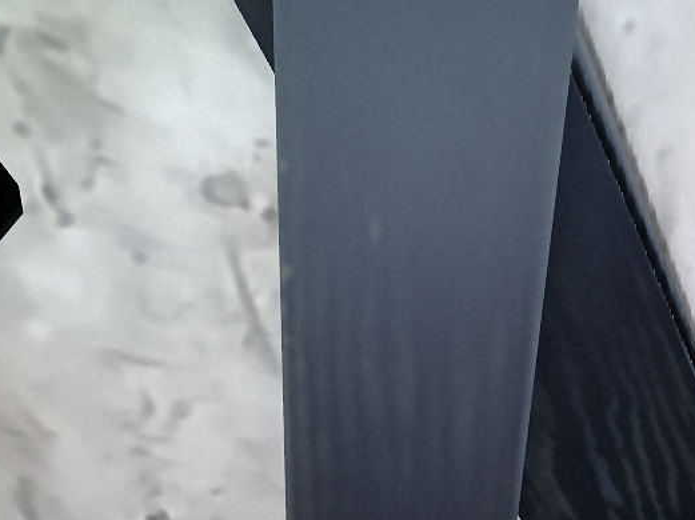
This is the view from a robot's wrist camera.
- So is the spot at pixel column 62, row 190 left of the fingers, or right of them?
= left
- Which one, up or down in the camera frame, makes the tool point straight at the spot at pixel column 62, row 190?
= down
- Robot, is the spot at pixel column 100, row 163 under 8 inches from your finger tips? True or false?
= True.
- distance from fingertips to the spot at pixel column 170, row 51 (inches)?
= 5
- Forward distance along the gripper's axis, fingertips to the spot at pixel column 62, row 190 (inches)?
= 4
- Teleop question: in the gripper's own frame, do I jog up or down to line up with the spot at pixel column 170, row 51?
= down
